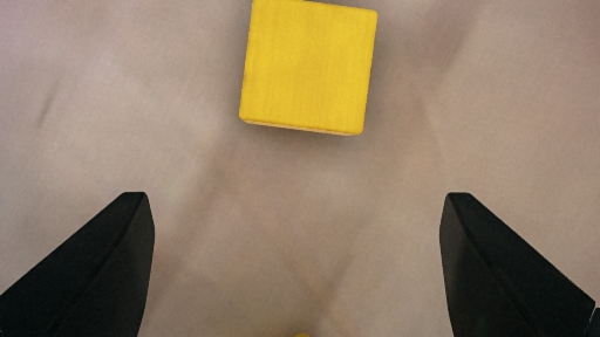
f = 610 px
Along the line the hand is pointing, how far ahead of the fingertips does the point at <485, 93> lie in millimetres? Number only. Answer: 70
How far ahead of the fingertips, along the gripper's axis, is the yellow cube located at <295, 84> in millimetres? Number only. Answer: 44
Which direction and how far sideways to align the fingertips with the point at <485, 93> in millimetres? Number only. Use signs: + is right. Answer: +55
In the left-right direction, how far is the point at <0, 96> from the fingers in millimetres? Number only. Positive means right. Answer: -83
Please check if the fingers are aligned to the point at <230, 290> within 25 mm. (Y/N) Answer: N
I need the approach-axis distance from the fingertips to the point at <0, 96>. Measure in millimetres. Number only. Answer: 65
